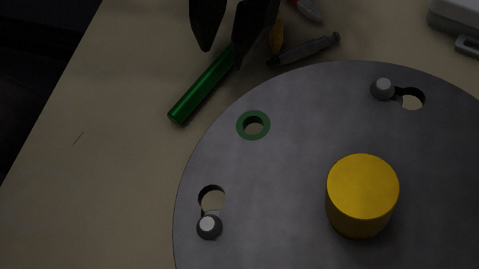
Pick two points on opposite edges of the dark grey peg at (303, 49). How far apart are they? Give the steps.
Actual size ~ 5.7 cm
Endpoints: (265, 64), (339, 35)
Apparent size = sqrt((339 - 265)**2 + (64 - 35)**2) = 79 px
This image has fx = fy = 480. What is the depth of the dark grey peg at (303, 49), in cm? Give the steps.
Distance = focal length * actual size / apparent size = 480 * 5.7 / 79 = 34.6 cm
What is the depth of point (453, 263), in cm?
16.0
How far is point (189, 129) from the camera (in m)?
0.34
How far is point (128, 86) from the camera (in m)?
0.36
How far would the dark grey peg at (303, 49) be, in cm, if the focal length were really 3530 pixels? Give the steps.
Distance = focal length * actual size / apparent size = 3530 * 5.7 / 79 = 254.7 cm
